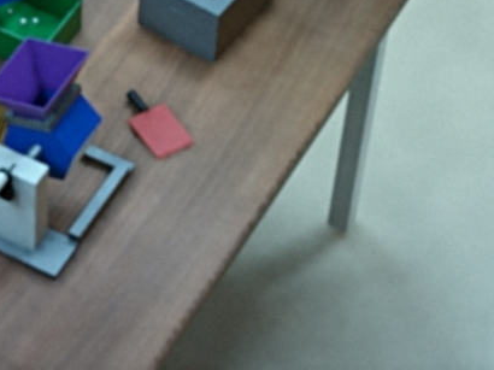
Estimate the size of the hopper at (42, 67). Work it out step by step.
True size ≈ 13.0 cm
Edges: (10, 110), (61, 44)
Size in pixels = √((61 − 10)² + (110 − 44)²) = 83 px
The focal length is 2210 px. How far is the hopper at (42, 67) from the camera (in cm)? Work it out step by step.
Distance = focal length × true size ÷ size in pixels = 2210 × 13.0 ÷ 83 = 346.1 cm
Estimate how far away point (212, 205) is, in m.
3.48
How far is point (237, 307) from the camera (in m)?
4.26
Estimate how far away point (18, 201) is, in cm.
332.2
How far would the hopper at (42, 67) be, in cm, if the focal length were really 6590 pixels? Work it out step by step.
Distance = focal length × true size ÷ size in pixels = 6590 × 13.0 ÷ 83 = 1032.2 cm
